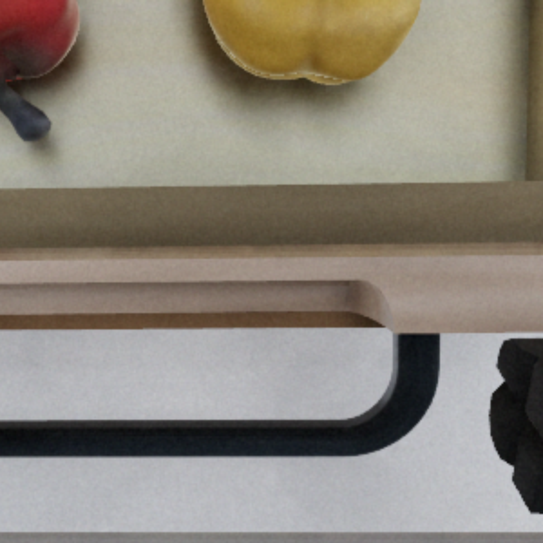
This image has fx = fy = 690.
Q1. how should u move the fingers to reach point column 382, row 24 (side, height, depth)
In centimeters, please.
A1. Right by 3.6 cm, up by 4.4 cm, forward by 9.1 cm

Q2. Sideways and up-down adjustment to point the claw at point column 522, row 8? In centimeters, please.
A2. Right by 9.0 cm, up by 4.6 cm

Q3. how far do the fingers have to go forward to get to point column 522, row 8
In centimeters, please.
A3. ~14.6 cm

